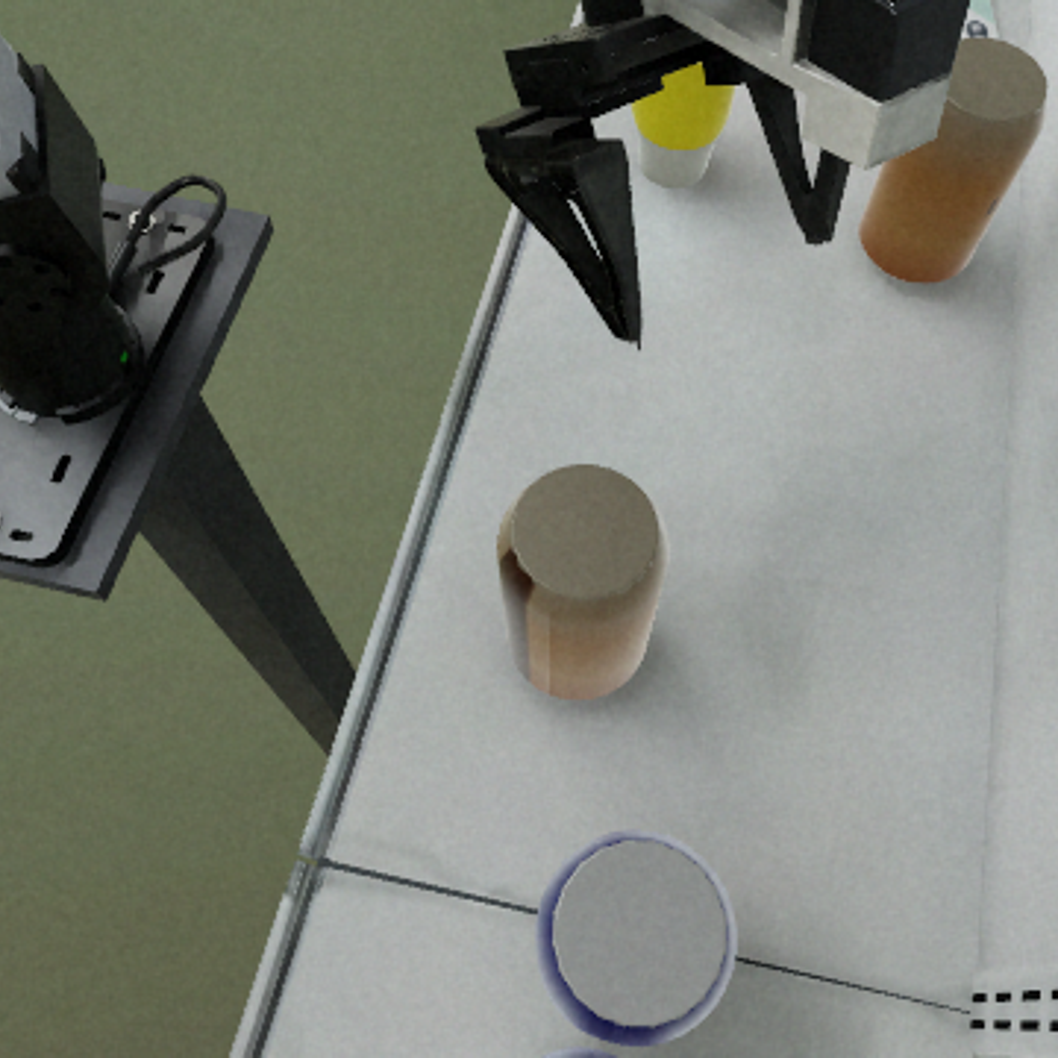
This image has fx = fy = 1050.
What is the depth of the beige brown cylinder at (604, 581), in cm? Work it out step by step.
True size ≈ 6.0 cm
Endpoints: (500, 581), (664, 581)
Size in the image = 664 - 500 = 164 px
Depth = focal length × true size / size in the image = 1050 × 6.0 / 164 = 38.4 cm
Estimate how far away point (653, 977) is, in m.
0.317
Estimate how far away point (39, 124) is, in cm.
38.3
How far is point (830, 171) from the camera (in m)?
0.391
